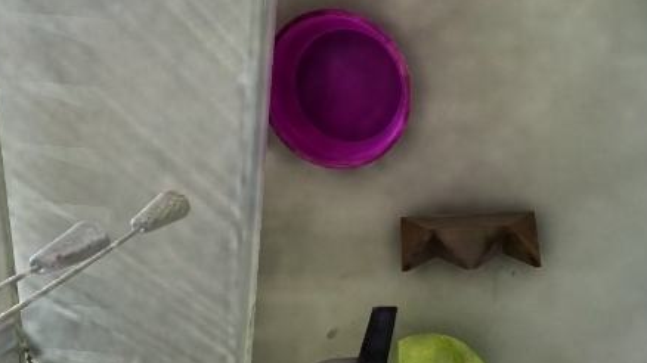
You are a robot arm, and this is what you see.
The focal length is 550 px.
Pixel (248, 166) or the brown folded strip at (519, 235): which one is farther away from the camera? Answer: The brown folded strip at (519, 235).
What's nearer the camera in this picture, pixel (92, 75) or pixel (573, 213)? Answer: Pixel (92, 75).
Depth reading at the purple cup at (324, 68), in m? Answer: 0.252 meters.
From this vantage point, how far off is pixel (457, 272), in m? Answer: 0.262 meters.
